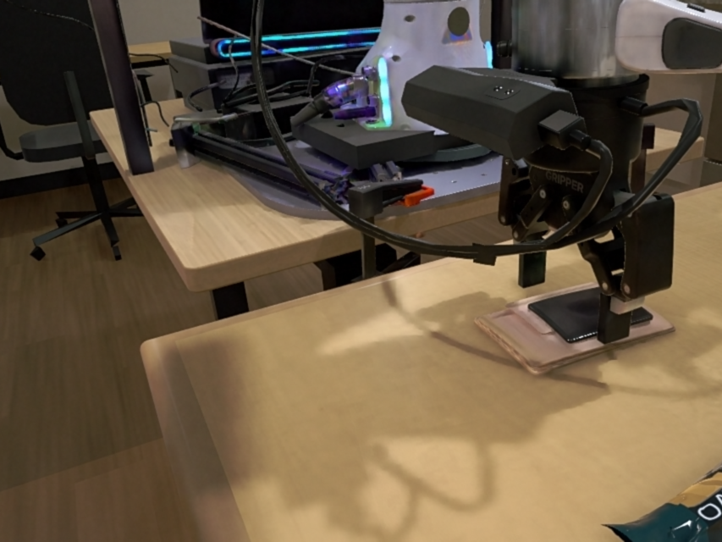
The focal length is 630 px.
What's the depth of pixel x=315, y=38 in this frame?
It's about 108.8 centimetres away.
What's the camera's distance to pixel x=655, y=439?
Depth: 34.6 centimetres.
Under 30 centimetres from the camera, pixel x=360, y=130? Answer yes or no.
No
Which is further into the scene, pixel x=371, y=443 or pixel x=434, y=373?
I think pixel x=434, y=373.
How much farther off is pixel x=533, y=172 than pixel x=667, y=417?
Roughly 7.9 centimetres.
How far is pixel x=655, y=439 to pixel x=667, y=417?
Just about 2.2 centimetres.
Pixel x=360, y=130 and pixel x=533, y=172: distance?
It comes to 34.4 centimetres.
